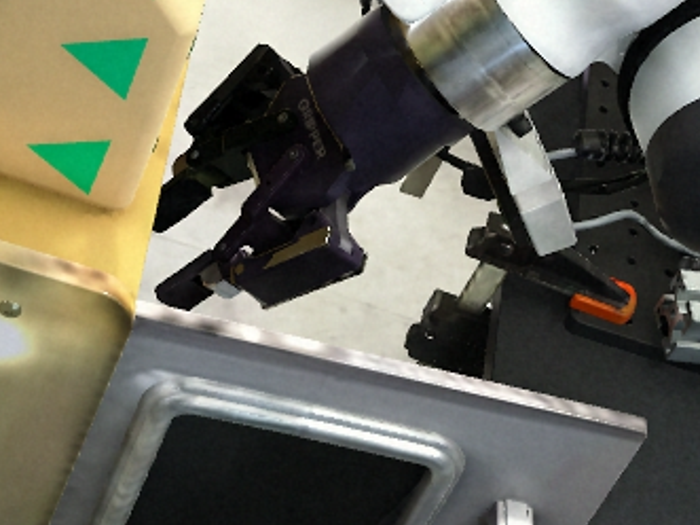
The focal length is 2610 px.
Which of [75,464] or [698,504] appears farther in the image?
[698,504]

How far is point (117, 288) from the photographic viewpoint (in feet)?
3.453

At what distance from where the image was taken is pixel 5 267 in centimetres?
104.1

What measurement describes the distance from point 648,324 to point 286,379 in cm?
50.8

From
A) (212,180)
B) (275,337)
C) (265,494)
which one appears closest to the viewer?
(275,337)

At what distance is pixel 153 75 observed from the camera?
3.398ft

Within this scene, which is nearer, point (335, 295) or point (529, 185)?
point (529, 185)

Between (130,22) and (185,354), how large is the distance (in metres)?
0.162

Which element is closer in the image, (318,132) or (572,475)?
(572,475)

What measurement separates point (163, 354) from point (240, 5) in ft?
5.423

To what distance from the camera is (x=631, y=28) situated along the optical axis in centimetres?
119.7

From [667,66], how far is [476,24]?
90 millimetres

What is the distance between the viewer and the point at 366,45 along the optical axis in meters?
1.215

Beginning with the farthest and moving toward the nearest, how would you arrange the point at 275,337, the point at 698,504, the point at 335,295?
1. the point at 335,295
2. the point at 698,504
3. the point at 275,337

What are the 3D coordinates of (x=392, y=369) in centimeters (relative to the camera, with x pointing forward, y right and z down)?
(111.6, 1.8, 4.6)

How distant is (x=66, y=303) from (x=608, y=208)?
64.9 cm

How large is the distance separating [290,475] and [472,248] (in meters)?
0.414

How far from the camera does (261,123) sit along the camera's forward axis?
126.3cm

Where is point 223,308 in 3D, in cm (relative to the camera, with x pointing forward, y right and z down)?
(245.4, -12.0, 4.3)

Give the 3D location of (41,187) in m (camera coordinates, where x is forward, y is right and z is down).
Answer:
(1.094, -0.130, -0.032)

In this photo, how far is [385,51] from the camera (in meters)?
1.207

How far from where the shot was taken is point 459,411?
113.2 cm

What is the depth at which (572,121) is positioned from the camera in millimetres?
1698
